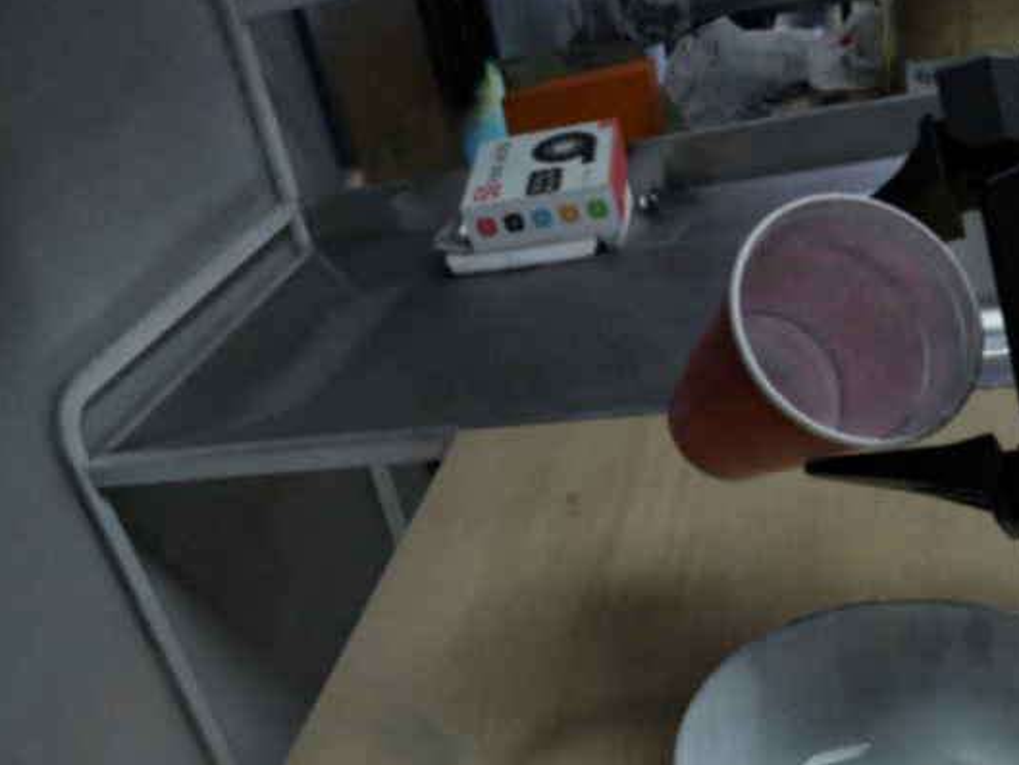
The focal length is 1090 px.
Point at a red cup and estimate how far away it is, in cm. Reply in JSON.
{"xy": [850, 330], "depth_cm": 45.1}
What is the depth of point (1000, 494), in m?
0.356
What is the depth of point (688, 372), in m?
0.446
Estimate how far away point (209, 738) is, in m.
1.113
